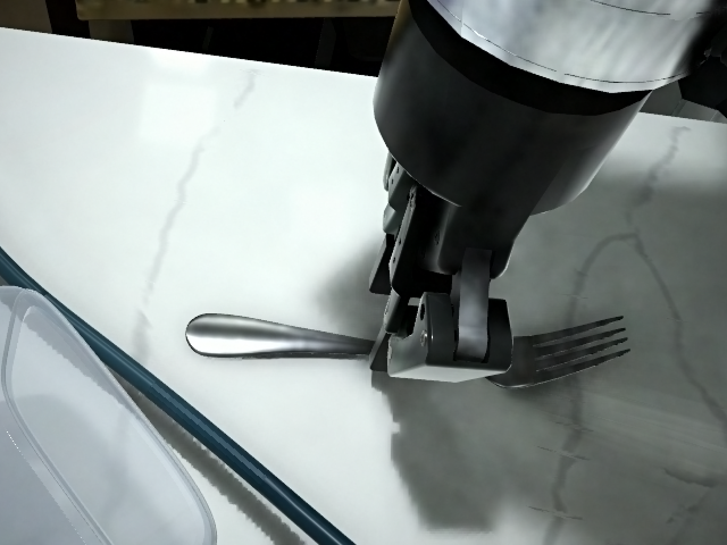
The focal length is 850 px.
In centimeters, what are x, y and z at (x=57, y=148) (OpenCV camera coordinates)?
(-14.7, -6.0, 40.8)

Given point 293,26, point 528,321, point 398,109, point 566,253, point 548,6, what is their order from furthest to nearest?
point 293,26 → point 566,253 → point 528,321 → point 398,109 → point 548,6

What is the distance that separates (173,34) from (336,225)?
3.844 ft

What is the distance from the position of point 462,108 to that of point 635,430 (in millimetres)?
217

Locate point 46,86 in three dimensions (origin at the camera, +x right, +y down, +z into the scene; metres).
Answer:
(-0.160, -0.094, 0.429)

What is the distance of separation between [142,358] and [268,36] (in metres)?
1.25

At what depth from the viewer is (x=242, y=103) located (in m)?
0.45

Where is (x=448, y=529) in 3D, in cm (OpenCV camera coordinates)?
(3.3, 10.2, 33.7)

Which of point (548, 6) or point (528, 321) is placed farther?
point (528, 321)

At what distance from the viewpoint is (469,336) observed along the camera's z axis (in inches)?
10.15

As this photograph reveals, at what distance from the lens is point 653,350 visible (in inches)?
16.09

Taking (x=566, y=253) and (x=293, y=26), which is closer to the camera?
(x=566, y=253)

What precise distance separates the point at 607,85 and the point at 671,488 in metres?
0.23

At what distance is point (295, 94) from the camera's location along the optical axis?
46.1 centimetres

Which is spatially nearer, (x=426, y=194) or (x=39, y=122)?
(x=426, y=194)

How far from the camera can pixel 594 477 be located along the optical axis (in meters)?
0.36

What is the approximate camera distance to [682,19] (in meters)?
0.18

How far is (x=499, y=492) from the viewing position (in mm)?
351

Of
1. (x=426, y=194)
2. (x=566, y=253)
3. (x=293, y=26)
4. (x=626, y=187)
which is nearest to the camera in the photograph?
(x=426, y=194)

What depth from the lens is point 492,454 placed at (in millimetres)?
360

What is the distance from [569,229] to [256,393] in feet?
0.62

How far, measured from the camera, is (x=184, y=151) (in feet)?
1.39

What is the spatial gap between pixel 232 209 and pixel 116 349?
0.11 metres
